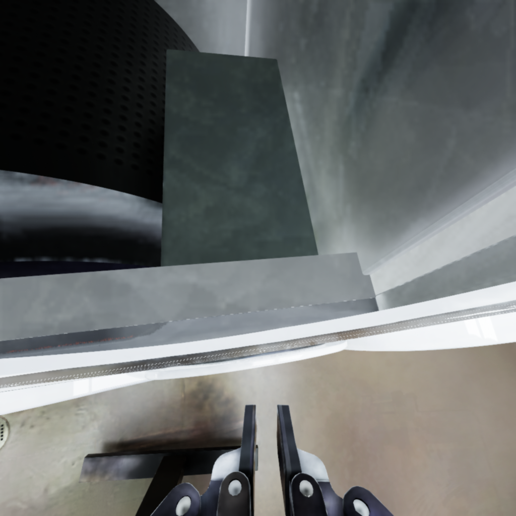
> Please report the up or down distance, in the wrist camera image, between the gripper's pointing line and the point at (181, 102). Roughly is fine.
25cm up
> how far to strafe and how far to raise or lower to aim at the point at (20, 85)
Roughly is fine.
23cm left, 26cm up
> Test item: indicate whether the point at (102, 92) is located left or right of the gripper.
left
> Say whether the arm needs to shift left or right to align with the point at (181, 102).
left
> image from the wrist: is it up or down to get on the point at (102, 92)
up
